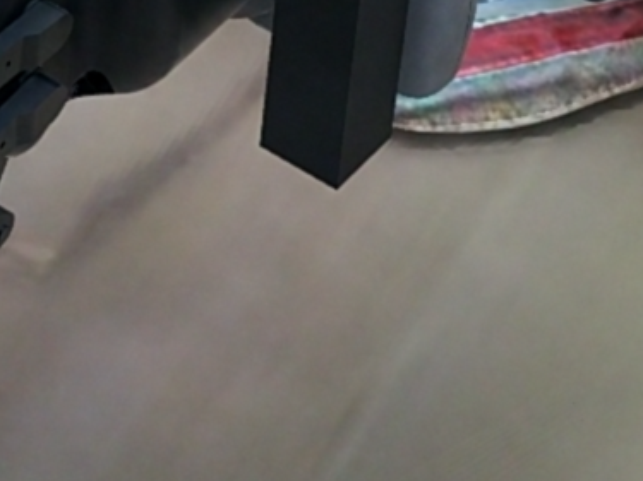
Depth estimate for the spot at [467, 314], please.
approximately 5.8 feet
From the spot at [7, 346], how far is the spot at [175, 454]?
approximately 0.2 feet
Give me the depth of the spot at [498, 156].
approximately 5.9 feet
